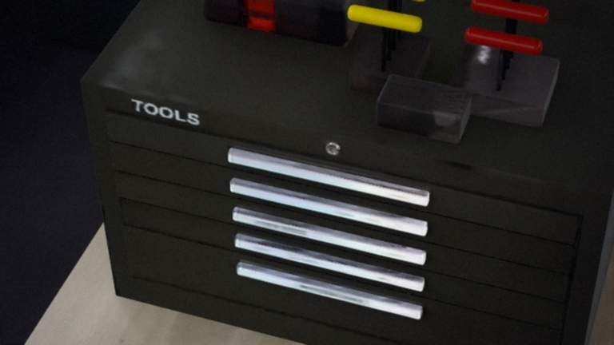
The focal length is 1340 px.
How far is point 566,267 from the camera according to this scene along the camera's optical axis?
166.1cm

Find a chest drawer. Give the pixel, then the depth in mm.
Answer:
(371, 239), 1741 mm

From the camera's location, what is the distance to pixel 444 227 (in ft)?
5.529

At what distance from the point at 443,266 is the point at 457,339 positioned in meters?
0.137

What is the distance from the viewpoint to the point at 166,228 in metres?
1.869

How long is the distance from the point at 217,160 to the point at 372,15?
0.938ft

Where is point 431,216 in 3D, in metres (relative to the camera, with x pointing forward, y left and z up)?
(1.681, -0.156, -0.056)

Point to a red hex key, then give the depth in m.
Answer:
[503,44], 1.592 m

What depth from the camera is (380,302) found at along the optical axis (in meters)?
1.804

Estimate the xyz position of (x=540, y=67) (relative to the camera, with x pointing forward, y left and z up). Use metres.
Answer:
(1.683, -0.293, 0.132)

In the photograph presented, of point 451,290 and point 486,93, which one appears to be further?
point 451,290

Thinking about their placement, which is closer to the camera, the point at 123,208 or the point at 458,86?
the point at 458,86

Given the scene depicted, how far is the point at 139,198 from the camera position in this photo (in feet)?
6.056

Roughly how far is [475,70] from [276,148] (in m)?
0.269

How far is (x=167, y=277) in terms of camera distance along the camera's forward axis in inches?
76.39

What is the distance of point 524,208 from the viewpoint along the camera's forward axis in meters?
1.619

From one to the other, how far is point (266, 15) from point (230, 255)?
339mm

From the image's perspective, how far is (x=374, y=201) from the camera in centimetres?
169.7

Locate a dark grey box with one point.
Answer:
[453, 108]

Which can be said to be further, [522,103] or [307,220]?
[307,220]

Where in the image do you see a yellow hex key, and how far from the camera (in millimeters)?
(358, 13), 1637 millimeters
